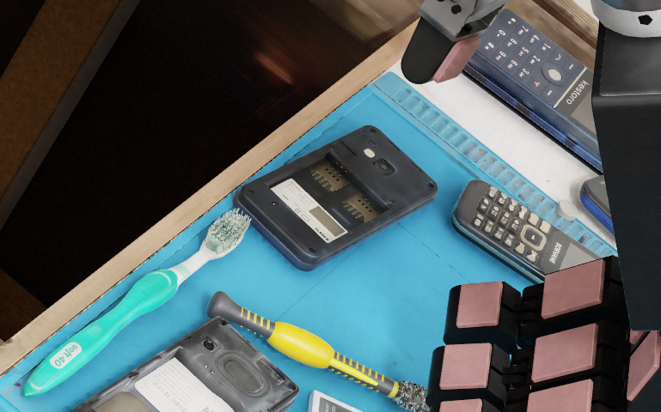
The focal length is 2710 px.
Please report the distance between the lens and the toothbrush @ <138, 304>. A rough figure will do. Answer: 1.2 m
How far does the spot at pixel <137, 177> lie from the point of view of this shot? A rough figure will do. Answer: 1.7 m
In this picture, how far from the camera is the spot at pixel <490, 121>? A rough figure will do. Answer: 1.4 m
Distance from the spot at pixel <315, 353> to the spot at pixel <515, 248>? A rough figure will do. Answer: 0.2 m
Estimate the distance between the camera and the spot at pixel <643, 213>. A rough figure will do. Answer: 1.0 m
